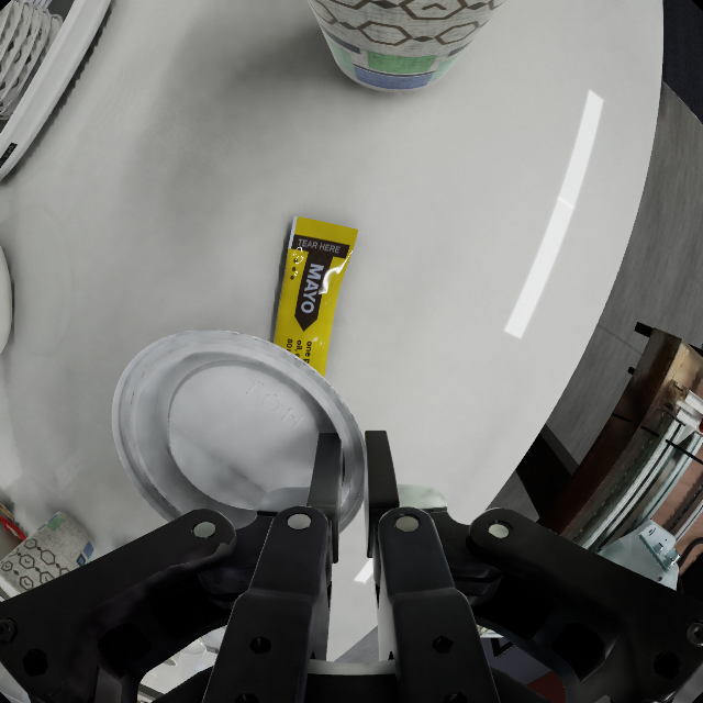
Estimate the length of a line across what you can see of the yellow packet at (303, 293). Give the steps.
Physical size ≈ 2.7 cm
Opposite edges: (281, 289), (336, 301)
Apparent size = √((336 - 281)² + (301 - 289)²) = 56 px
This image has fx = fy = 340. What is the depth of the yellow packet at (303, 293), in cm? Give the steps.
Distance = focal length × physical size / apparent size = 340 × 2.7 / 56 = 16.4 cm
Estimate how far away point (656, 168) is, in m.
0.782
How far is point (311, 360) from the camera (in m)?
0.163
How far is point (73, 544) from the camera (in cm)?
21.5
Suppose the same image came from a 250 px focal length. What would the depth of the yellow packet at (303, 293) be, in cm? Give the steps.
Distance = focal length × physical size / apparent size = 250 × 2.7 / 56 = 12.1 cm
